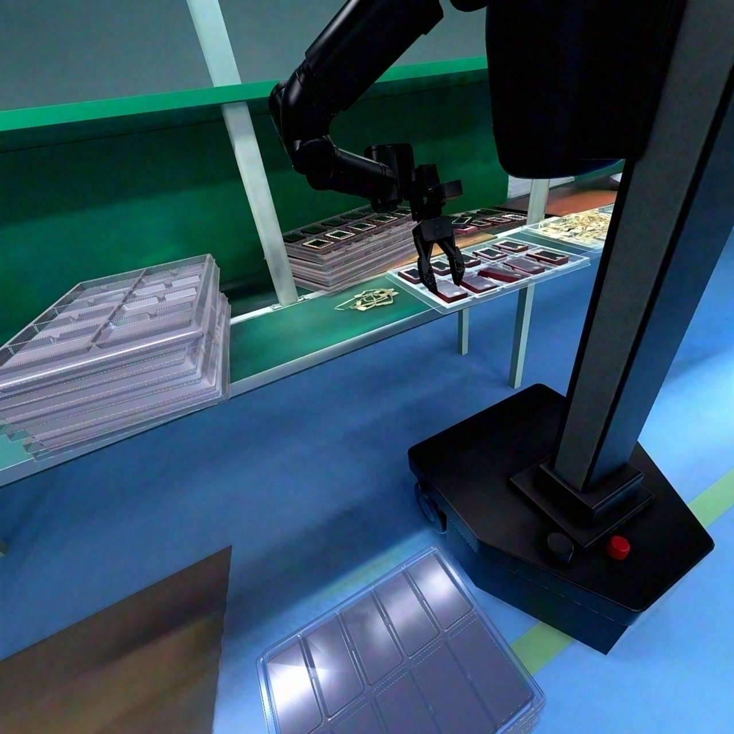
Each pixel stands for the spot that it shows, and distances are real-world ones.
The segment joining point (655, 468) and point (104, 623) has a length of 166.5 centimetres.
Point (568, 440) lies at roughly 73.0 centimetres from the camera.
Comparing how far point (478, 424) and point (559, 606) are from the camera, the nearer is point (559, 606).
